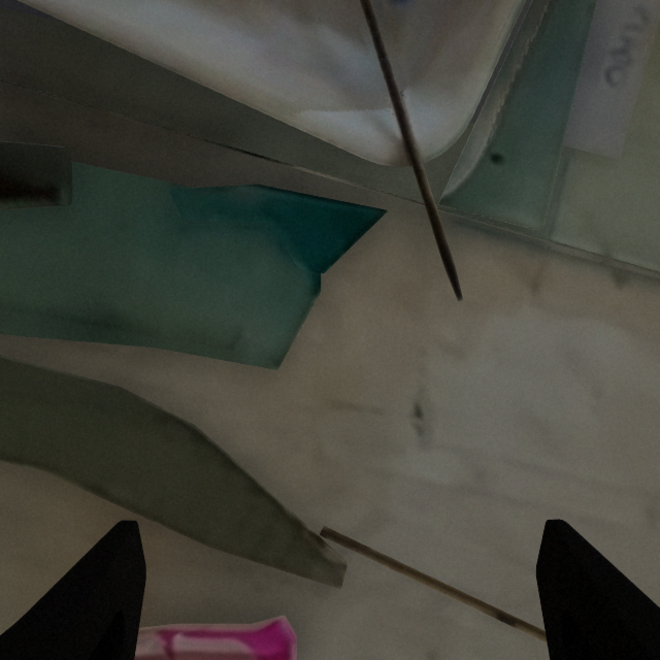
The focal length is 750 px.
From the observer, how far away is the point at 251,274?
223mm

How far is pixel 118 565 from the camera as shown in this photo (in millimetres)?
119

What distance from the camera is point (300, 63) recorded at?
210mm

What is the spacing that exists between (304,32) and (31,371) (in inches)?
5.03

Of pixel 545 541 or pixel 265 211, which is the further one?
pixel 265 211

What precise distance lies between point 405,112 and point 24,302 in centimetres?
12.4

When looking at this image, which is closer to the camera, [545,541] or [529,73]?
[545,541]

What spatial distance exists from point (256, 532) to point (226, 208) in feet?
0.33

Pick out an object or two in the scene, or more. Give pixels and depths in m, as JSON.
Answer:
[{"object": "skewer", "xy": [384, 62], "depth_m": 0.198}]

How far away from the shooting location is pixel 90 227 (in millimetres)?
221

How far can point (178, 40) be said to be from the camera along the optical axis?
0.20 metres

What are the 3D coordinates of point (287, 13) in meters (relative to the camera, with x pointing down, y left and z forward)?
(-0.088, 0.012, 0.209)

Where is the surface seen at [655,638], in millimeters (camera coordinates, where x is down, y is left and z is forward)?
(39, -41, 95)

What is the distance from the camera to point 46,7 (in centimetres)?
19.4

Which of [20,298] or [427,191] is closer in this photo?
[427,191]

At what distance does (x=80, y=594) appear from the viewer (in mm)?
106

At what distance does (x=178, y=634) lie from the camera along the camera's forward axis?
0.23 m

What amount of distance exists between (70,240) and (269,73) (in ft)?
0.25
